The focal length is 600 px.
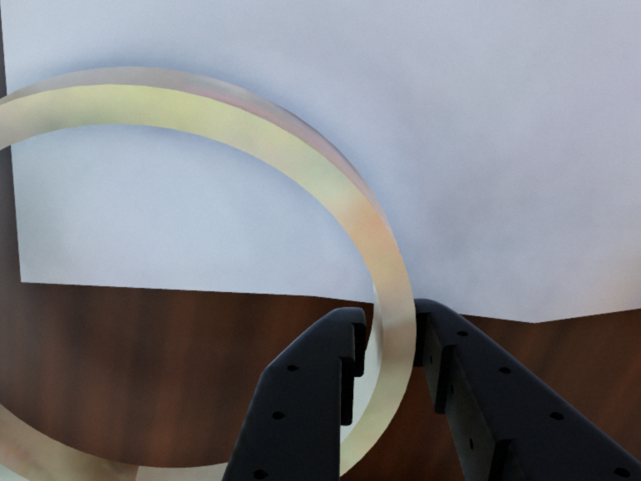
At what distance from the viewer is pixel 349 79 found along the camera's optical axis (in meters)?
0.109

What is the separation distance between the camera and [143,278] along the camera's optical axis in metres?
0.127

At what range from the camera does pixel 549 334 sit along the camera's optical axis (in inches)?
5.60

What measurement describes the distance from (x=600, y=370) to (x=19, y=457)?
0.129 m

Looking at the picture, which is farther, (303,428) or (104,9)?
(104,9)

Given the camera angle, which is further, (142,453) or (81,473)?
(142,453)

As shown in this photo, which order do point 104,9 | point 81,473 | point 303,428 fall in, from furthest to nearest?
point 81,473 > point 104,9 > point 303,428

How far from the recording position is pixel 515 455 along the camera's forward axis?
75mm

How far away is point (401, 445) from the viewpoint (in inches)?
6.20

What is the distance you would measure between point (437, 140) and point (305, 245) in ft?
0.110

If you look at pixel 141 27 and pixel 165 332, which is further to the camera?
pixel 165 332

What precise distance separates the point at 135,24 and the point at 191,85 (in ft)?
0.089

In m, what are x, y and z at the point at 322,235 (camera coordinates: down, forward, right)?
(-0.001, 0.124, 0.000)

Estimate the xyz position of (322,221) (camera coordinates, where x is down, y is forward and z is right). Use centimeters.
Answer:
(-0.4, 12.3, 0.0)

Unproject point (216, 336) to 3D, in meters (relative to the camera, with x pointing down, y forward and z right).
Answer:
(0.022, 0.138, -0.024)

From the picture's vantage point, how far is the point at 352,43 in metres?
0.106

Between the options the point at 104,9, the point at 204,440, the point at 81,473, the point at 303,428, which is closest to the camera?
the point at 303,428

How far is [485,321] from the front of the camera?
0.458 feet

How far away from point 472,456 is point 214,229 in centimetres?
6.4

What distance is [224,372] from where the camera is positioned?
0.470ft

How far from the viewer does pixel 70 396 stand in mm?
145

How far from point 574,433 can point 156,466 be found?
115 mm
